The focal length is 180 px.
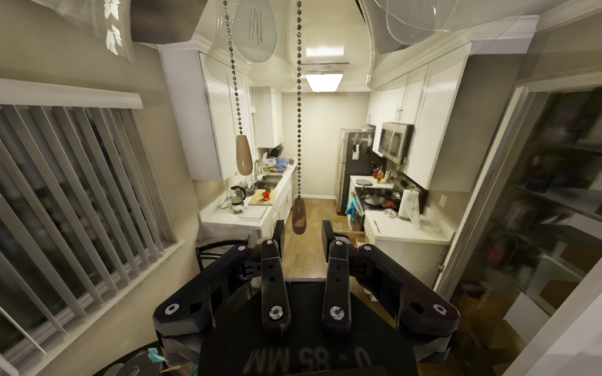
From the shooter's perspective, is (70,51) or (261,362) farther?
(70,51)

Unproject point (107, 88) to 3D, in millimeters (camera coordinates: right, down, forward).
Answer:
(-1085, -558, 993)

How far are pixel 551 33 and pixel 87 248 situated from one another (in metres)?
2.792

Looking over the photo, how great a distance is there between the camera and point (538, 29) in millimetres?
986

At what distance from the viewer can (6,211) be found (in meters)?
0.723

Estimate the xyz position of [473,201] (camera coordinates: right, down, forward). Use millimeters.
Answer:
(983, 75, 1010)

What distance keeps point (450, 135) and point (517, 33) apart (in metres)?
0.594

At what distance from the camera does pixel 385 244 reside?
1.675 m

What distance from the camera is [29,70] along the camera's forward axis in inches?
28.76

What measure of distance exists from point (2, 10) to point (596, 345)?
2292 mm

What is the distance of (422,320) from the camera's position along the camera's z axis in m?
0.075

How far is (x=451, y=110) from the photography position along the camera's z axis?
1.212 metres

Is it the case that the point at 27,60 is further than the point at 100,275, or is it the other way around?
the point at 100,275

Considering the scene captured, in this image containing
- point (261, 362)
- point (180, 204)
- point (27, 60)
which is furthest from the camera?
point (180, 204)

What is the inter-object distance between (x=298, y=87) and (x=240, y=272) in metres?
0.145

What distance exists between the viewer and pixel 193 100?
139.5cm

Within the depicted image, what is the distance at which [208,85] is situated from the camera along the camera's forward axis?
1.354 metres
